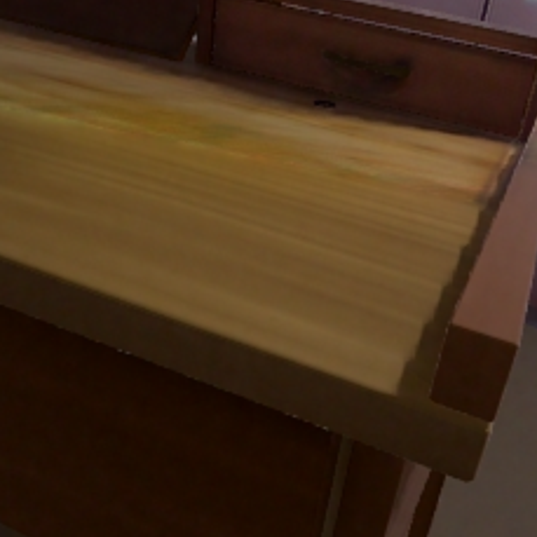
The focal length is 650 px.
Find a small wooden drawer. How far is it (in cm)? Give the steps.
Pixel: (366, 59)
Opposite edges: (363, 100), (379, 26)
Apparent span = √((379 - 363)² + (100 - 26)²) = 76 px
Physical span ≈ 5.7 cm
Depth = focal length × physical span / apparent span = 650 × 5.7 / 76 = 48.8 cm
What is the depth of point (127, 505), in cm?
23.1
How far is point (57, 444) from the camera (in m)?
0.233
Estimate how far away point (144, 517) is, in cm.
23.0
